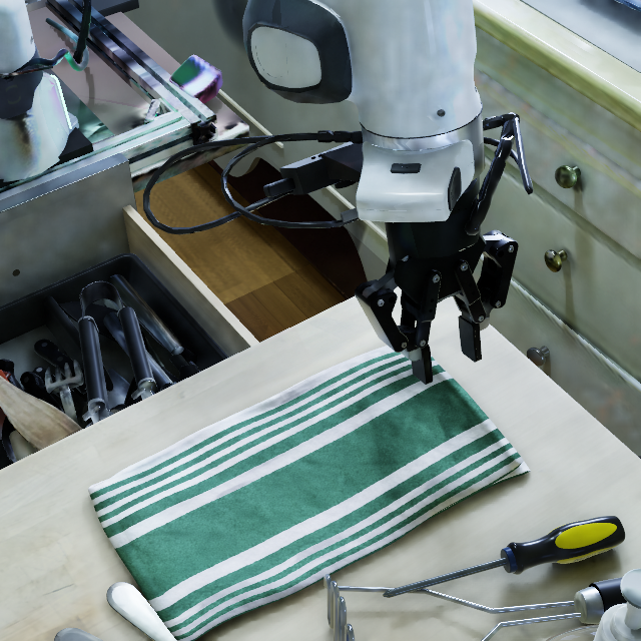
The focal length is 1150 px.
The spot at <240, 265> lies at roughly 2.49 meters from the camera.
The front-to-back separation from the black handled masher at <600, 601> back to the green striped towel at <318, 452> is 0.13 meters.
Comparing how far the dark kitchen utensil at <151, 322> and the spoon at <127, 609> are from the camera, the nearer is the spoon.
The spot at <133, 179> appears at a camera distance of 1.51 meters.
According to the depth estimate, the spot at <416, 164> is 0.79 meters from the camera.
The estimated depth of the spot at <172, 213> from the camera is 2.62 meters.
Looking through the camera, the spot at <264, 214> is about 2.59 meters away.
